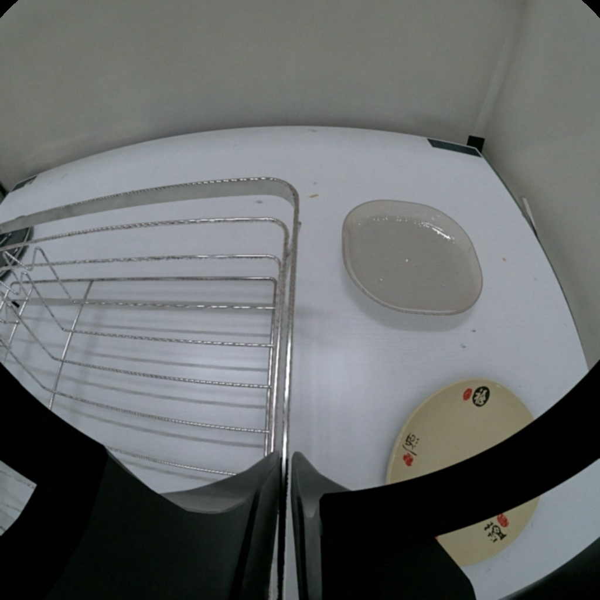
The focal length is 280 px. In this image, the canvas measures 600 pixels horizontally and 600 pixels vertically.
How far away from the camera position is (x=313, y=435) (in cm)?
19.5

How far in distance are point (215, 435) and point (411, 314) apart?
0.645ft

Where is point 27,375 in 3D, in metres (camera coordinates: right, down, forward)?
(-0.306, 0.085, 0.205)

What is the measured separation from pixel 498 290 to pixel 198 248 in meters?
0.331

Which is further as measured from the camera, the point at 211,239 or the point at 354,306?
the point at 211,239

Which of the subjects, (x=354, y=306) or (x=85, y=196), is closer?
(x=354, y=306)

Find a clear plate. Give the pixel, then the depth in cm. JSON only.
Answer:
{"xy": [420, 239], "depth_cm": 29.0}

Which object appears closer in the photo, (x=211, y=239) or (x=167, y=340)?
(x=167, y=340)

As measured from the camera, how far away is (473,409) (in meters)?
0.196

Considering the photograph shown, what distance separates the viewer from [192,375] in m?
0.218

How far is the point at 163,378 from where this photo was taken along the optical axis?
0.600ft

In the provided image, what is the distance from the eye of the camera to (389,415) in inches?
7.94

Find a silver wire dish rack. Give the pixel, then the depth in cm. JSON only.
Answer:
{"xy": [197, 188], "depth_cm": 16.5}

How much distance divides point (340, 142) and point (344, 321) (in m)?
0.314

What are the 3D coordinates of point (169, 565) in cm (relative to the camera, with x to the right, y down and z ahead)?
(-1.1, 2.2, 1.4)

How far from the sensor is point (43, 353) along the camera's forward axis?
0.220 meters

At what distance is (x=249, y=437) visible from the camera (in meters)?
0.194

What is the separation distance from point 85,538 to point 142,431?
0.783ft

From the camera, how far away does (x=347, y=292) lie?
0.847 ft
